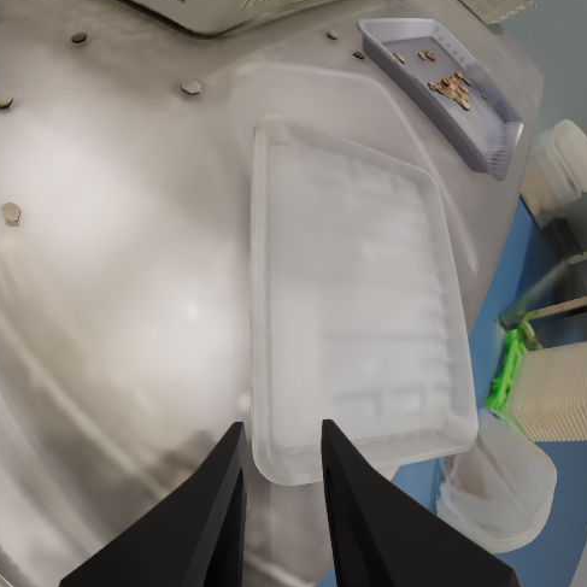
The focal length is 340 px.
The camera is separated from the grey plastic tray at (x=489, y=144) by 13in.
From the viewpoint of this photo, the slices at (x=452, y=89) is 13in away.
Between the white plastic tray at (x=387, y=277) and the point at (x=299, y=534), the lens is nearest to the point at (x=299, y=534).
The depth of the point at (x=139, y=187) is 6in.
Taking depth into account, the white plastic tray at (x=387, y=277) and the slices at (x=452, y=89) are 12in apart.
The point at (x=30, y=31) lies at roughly 5in from the camera.
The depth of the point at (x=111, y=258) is 5in.
